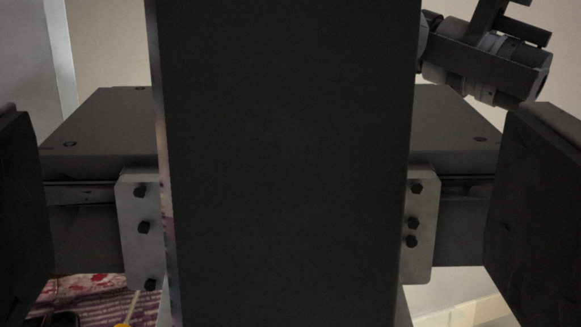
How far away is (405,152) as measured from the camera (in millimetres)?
83

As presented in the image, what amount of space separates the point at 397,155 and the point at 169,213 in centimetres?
3.5

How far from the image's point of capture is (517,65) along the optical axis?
51.4cm

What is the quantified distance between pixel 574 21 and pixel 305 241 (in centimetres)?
136.8

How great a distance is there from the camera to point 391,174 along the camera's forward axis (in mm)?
84

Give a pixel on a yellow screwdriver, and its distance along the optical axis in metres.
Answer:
(127, 317), 0.370 metres

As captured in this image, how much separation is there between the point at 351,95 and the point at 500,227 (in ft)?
0.088

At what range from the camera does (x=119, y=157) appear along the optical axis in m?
0.179

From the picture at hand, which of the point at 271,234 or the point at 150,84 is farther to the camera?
the point at 150,84

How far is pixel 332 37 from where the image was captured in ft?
0.250

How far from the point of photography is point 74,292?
15.71 inches

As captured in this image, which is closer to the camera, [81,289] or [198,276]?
[198,276]

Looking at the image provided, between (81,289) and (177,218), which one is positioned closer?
(177,218)

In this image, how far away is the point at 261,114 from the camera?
8.0cm

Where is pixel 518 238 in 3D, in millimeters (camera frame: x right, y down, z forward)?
(28, 9, 71)

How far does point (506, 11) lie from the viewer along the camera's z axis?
1172 millimetres

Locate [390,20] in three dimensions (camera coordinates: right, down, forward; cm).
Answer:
(1.3, -1.9, 7.6)

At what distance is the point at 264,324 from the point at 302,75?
4.1 cm
